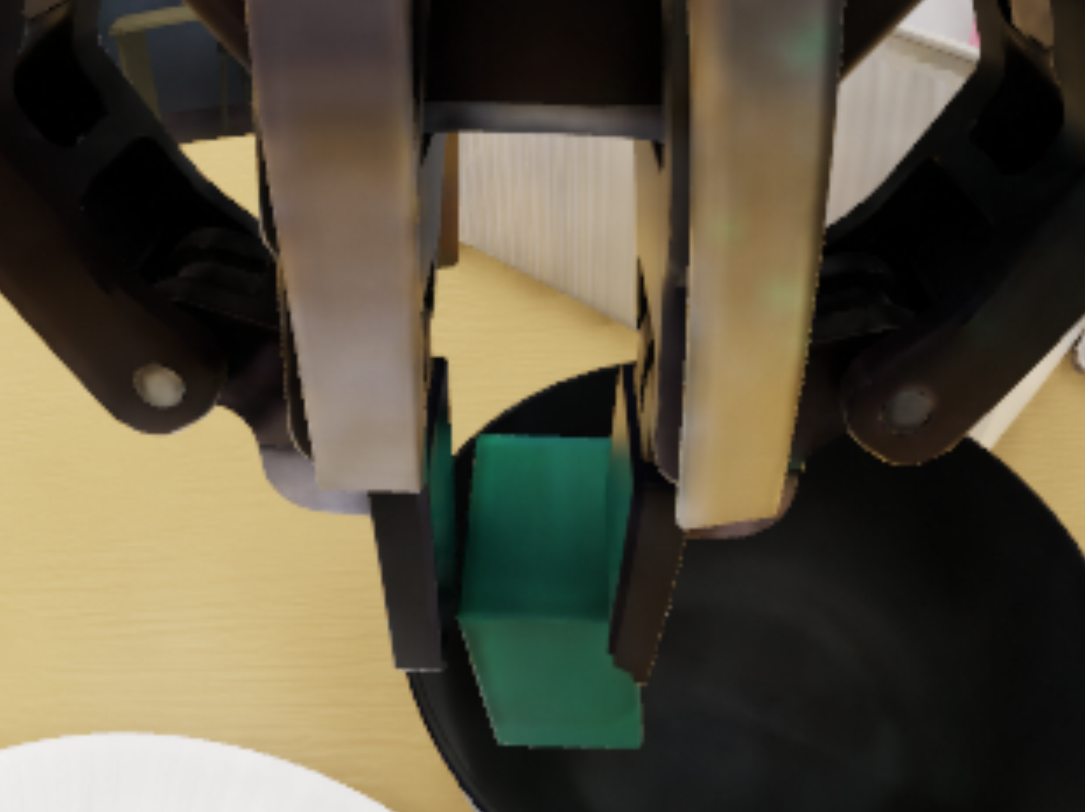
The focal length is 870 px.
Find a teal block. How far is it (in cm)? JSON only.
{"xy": [519, 516], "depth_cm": 11.5}
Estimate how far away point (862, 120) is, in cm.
22.2
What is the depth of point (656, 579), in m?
0.10
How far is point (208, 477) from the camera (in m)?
0.31
